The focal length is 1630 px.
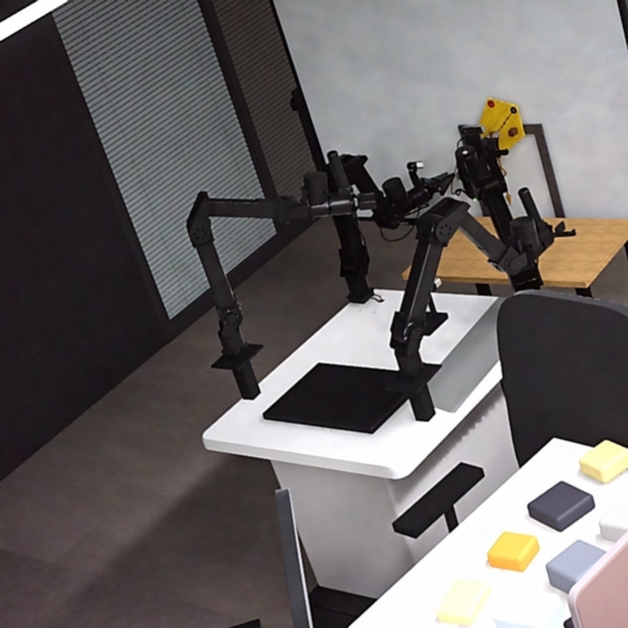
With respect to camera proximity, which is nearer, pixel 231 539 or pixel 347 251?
pixel 347 251

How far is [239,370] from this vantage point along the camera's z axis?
175.23 inches

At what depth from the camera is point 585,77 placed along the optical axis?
183.22 inches

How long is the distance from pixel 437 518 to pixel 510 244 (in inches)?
29.65

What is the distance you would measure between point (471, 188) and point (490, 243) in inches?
26.27

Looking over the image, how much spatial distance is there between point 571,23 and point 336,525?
1.54 meters

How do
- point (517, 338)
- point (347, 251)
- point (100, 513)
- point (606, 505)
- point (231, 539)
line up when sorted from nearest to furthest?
point (606, 505), point (517, 338), point (347, 251), point (231, 539), point (100, 513)

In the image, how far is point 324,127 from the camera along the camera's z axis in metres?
5.32

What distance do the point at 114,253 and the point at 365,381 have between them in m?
2.27

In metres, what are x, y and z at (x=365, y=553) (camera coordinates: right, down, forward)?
(0.137, 0.641, 4.375)

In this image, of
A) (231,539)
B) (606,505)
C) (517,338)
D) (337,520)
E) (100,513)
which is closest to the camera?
(606,505)

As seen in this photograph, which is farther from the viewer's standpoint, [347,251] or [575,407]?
[347,251]

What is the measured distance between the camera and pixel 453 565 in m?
3.51

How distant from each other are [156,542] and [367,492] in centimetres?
134.4

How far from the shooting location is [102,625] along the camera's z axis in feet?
16.55

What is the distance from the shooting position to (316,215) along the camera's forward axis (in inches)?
169.77

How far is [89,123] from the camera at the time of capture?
621.5 cm

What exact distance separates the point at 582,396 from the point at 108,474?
2.56m

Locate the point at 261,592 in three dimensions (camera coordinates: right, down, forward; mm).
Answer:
(-160, 843, 4948)

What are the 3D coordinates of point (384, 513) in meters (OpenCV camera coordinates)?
(0.183, 0.515, 4.227)

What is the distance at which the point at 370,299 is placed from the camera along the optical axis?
4.82 metres

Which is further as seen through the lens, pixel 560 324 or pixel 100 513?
pixel 100 513

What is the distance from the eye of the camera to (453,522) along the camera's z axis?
3909mm
